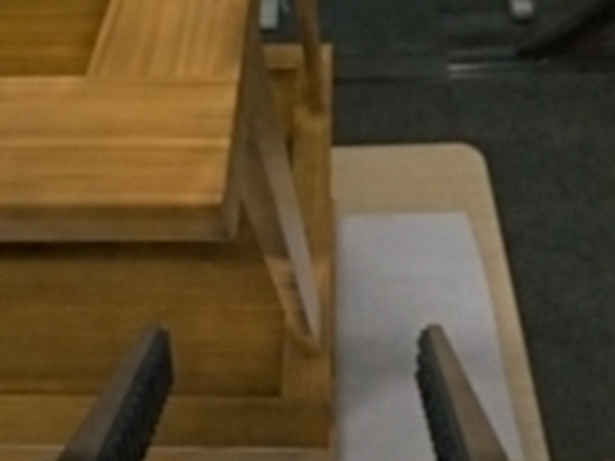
Quick one: the spot at pixel column 163, row 311 or the spot at pixel column 157, row 369, which is farther out from the camera?

the spot at pixel column 163, row 311

Can you tell how far the spot at pixel column 599, row 53 is from the camera? No need to be exact.

143 centimetres

Give the 3D distance separating the spot at pixel column 25, row 446 and the spot at pixel column 148, row 115. No need to be exact.

21 centimetres

Please determine how far apart the spot at pixel column 163, row 311 and the spot at pixel column 599, row 53 are. No need to be exact.

153 centimetres

Can you tell me which is farther away, the spot at pixel column 148, row 115 or the spot at pixel column 236, row 383?

the spot at pixel column 236, row 383

Quick one: depth of the spot at pixel column 302, row 183? No need to be exact.

28 centimetres

Measure the straight-line distance from the spot at pixel column 236, row 383 to the spot at pixel column 302, row 183. No need to be exact.

10 centimetres

Checking: how far is the spot at pixel column 25, row 446 from my camera right now? No need to be exact.

23 centimetres

